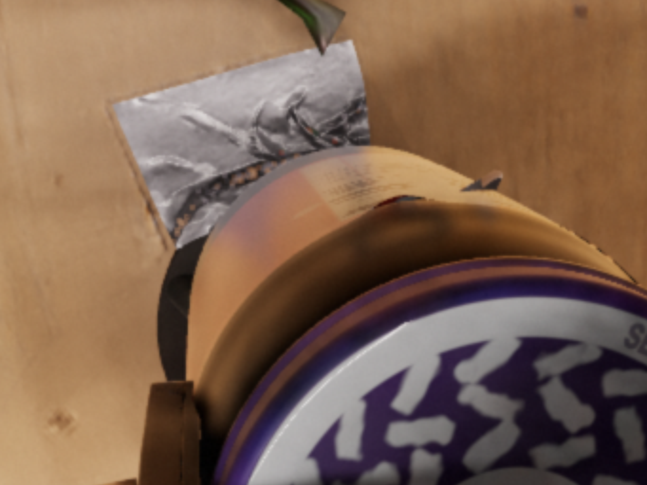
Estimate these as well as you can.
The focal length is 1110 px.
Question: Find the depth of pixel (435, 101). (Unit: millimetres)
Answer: ~326 millimeters

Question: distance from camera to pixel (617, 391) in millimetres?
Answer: ~119 millimeters

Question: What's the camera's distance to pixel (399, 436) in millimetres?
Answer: ~117 millimeters

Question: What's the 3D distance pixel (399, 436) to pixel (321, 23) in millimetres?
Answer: ~201 millimeters

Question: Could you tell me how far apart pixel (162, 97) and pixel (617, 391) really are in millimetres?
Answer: ~221 millimeters

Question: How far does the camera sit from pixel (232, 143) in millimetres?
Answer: ~324 millimeters

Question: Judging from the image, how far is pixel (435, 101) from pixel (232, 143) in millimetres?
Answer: ~60 millimeters

